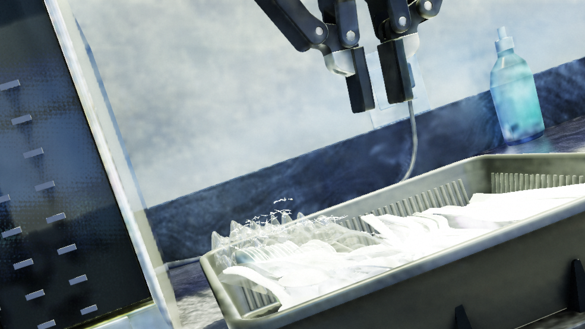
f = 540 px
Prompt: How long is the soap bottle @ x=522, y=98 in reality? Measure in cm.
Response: 20 cm

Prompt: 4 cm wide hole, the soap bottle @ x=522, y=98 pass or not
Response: Nope

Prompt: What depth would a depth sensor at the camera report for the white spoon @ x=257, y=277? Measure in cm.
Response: 39 cm

